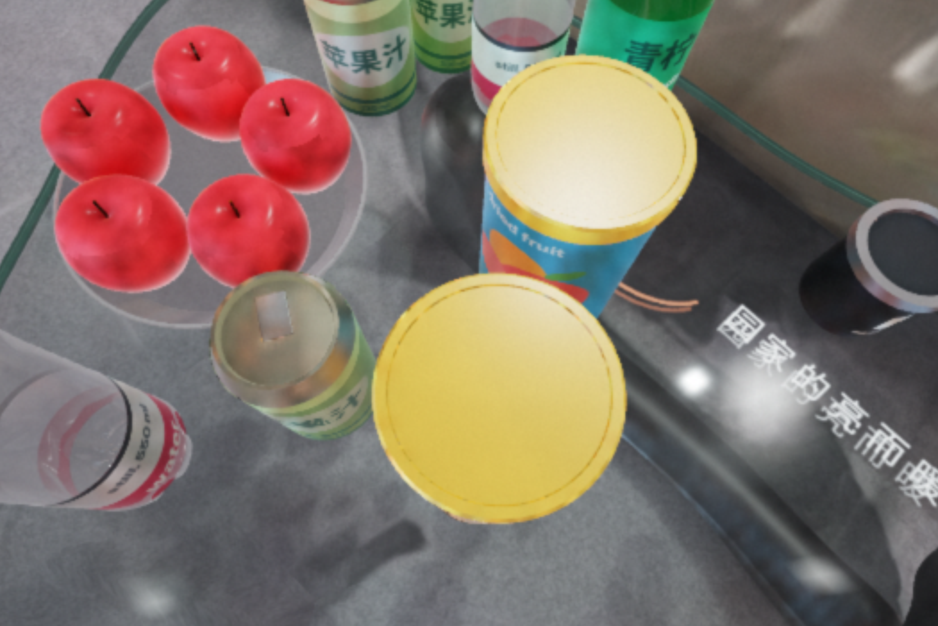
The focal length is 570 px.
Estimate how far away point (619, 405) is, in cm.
15.7
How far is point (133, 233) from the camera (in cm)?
31.8
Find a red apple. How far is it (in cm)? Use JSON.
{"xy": [195, 76], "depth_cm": 35.4}
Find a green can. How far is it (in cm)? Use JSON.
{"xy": [293, 328], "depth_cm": 25.6}
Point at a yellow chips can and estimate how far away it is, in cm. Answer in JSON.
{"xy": [513, 431], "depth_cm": 15.5}
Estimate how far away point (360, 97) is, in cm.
40.6
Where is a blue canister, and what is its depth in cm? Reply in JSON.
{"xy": [594, 210], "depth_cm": 17.9}
